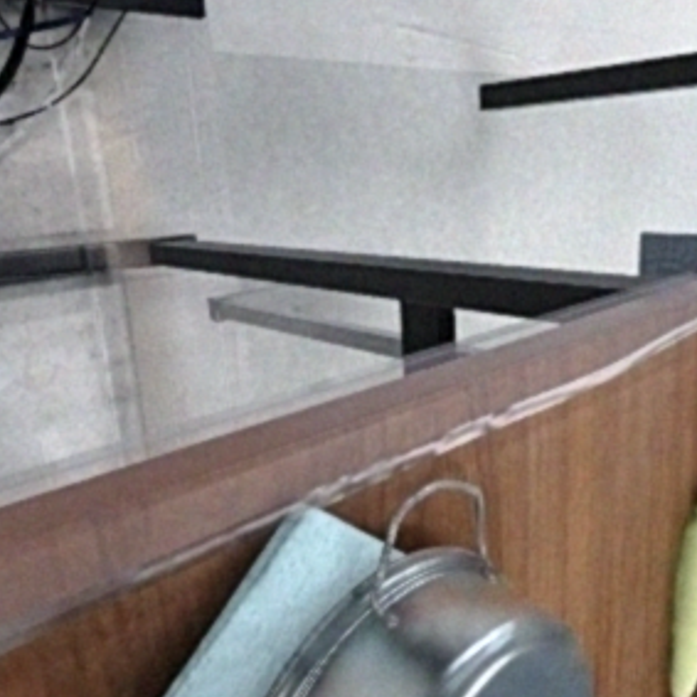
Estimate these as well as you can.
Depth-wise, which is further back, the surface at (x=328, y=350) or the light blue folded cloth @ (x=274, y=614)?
the surface at (x=328, y=350)
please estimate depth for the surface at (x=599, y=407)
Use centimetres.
23.4 centimetres
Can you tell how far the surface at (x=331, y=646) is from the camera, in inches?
5.7 inches
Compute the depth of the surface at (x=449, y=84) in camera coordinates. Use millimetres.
1096 millimetres
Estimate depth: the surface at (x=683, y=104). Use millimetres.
1561 millimetres
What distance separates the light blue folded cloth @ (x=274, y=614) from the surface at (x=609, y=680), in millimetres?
189 millimetres
